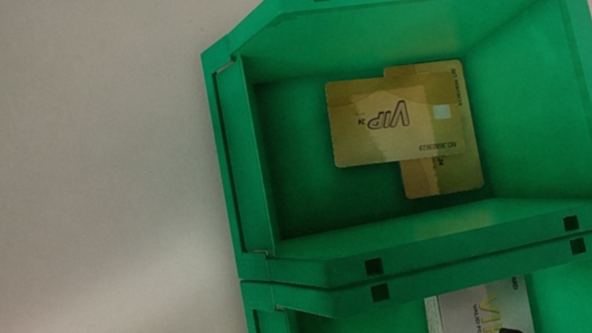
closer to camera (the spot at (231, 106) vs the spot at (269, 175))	the spot at (231, 106)
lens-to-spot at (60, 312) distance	0.187 meters
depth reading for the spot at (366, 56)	0.196 meters
